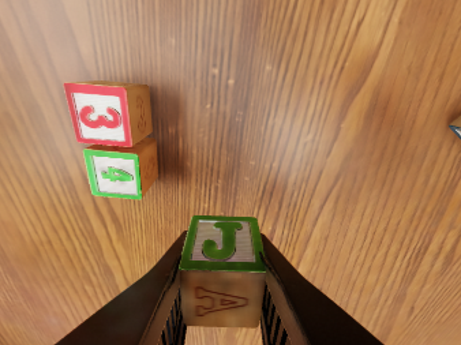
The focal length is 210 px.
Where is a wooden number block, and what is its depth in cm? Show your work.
Pixel: (107, 100)
Endpoints: (107, 80), (107, 144)
Size in the image = 144 - 80 = 64 px
Real size: about 3.2 cm
Distance from the camera = focal length * real size / size in the image = 210 * 3.2 / 64 = 10.5 cm
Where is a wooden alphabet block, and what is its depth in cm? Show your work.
Pixel: (210, 259)
Endpoints: (179, 272), (265, 272)
Size in the image = 265 - 179 = 86 px
Real size: about 2.8 cm
Distance from the camera = focal length * real size / size in the image = 210 * 2.8 / 86 = 6.8 cm
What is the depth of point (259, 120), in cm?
13.1
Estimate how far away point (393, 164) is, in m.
0.14
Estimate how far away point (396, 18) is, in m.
0.11
